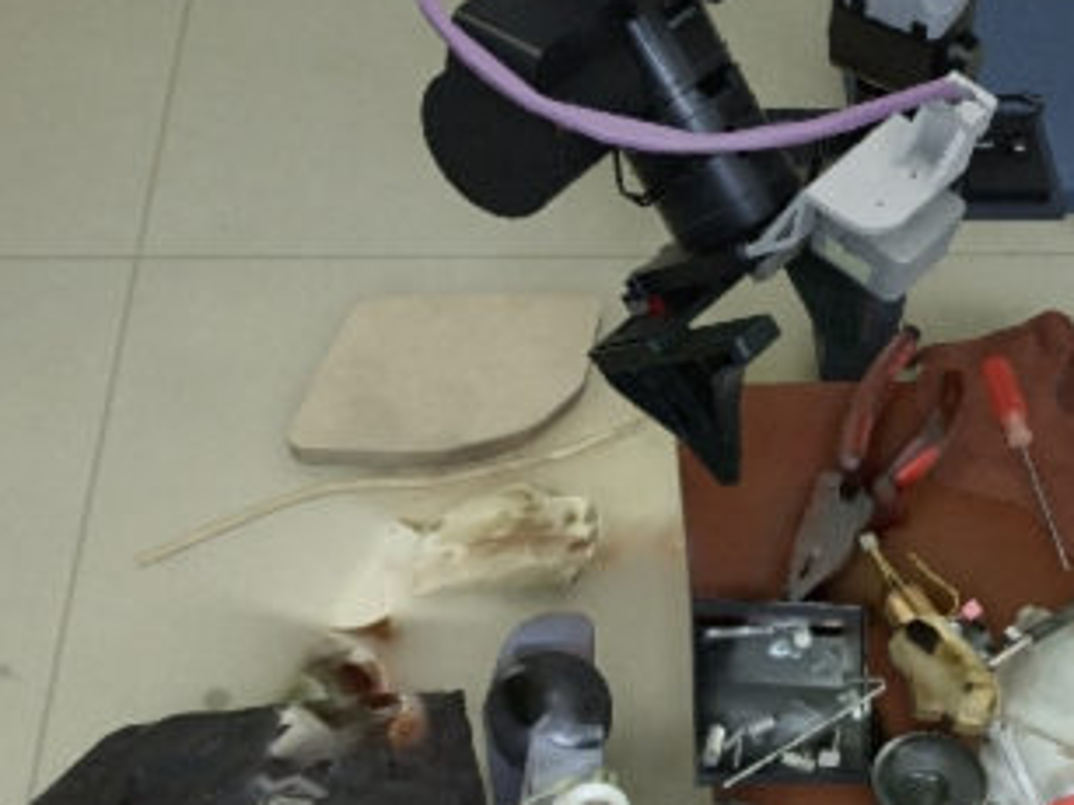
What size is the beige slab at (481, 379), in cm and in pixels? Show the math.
Physical span ≈ 19.9 cm
Endpoints: (311, 384), (587, 377)
Apparent span = √((587 − 311)² + (384 − 377)²) = 276 px
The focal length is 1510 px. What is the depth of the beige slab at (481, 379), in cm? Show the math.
Depth = focal length × physical span / apparent span = 1510 × 19.9 / 276 = 108.9 cm
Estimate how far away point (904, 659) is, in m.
0.771
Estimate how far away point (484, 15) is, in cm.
49.8
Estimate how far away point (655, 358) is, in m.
0.593
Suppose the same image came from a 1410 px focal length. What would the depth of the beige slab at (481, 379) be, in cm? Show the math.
Depth = focal length × physical span / apparent span = 1410 × 19.9 / 276 = 101.7 cm
